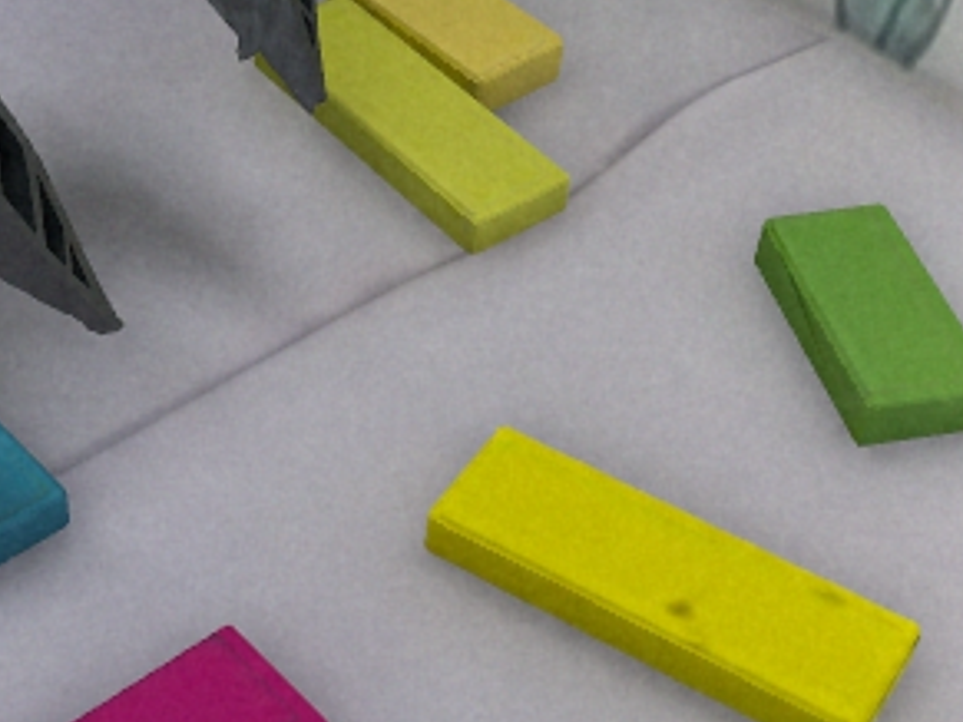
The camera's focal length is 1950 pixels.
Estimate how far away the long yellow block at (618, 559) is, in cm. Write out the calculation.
True size ≈ 9.0 cm
Edges: (460, 477), (886, 698)
Size in the image = √((886 - 460)² + (698 - 477)²) = 480 px
Distance = focal length · true size / size in the image = 1950 · 9.0 / 480 = 36.6 cm
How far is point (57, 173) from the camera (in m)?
0.475
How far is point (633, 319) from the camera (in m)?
0.439
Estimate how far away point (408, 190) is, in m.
0.463
